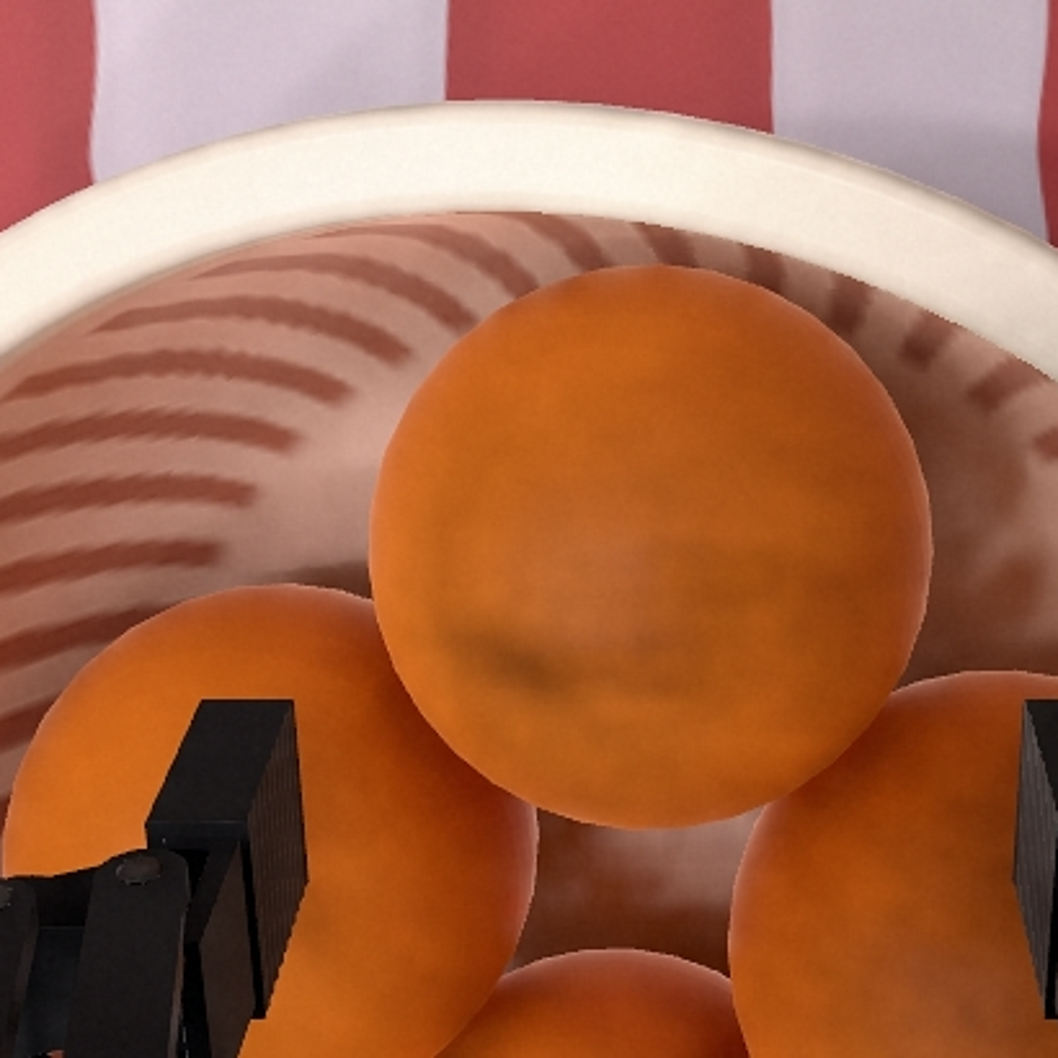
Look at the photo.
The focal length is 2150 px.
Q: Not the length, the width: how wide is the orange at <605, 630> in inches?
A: 2.3 in
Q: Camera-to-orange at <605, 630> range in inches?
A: 8.1 in
